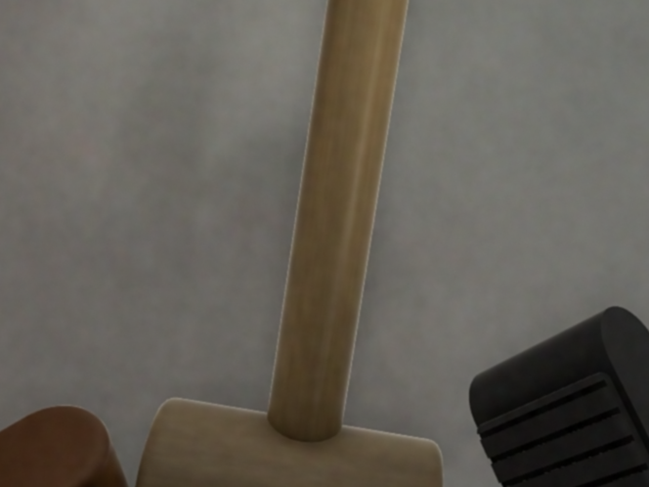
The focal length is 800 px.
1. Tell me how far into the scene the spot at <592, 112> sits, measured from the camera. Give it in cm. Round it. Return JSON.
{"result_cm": 17}
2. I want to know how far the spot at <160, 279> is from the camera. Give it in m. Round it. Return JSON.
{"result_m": 0.18}
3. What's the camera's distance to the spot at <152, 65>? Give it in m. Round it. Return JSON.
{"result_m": 0.17}
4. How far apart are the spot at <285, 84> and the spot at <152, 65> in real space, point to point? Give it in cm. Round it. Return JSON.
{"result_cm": 3}
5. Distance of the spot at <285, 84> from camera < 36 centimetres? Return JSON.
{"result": true}
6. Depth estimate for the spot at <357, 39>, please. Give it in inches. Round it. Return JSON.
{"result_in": 5}
